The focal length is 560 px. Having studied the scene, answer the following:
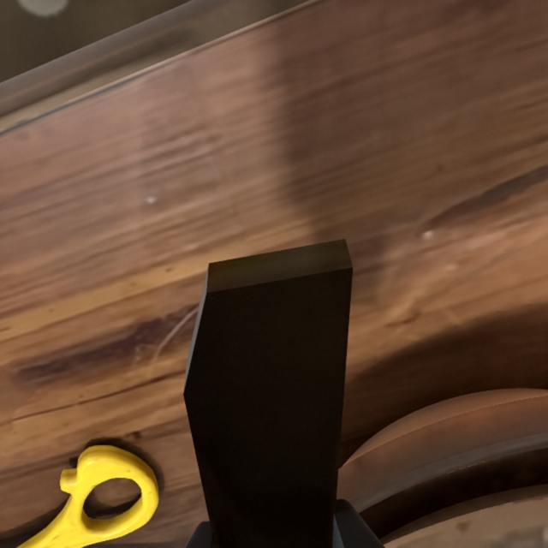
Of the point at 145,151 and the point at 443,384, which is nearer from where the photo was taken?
the point at 145,151

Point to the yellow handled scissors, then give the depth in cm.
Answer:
(95, 467), 22.5 cm

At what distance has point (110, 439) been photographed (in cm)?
23.3

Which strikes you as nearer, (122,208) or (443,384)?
(122,208)

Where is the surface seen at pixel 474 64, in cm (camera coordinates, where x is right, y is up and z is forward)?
(5.5, 5.8, 15.4)

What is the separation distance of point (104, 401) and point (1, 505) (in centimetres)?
8.7

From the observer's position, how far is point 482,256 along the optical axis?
0.191m

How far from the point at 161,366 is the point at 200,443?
5.28 inches

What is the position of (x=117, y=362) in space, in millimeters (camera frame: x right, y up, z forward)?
(-58, -33, 209)

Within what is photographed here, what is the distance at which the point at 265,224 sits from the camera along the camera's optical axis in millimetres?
179

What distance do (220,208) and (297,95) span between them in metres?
0.042

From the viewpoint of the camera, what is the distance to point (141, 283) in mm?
189

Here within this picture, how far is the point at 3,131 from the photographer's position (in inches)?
6.16

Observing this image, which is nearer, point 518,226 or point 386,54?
point 386,54

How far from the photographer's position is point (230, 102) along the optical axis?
6.13 inches

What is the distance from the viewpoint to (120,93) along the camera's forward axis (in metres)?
0.153

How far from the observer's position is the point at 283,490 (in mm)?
90

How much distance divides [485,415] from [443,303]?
4.4 centimetres
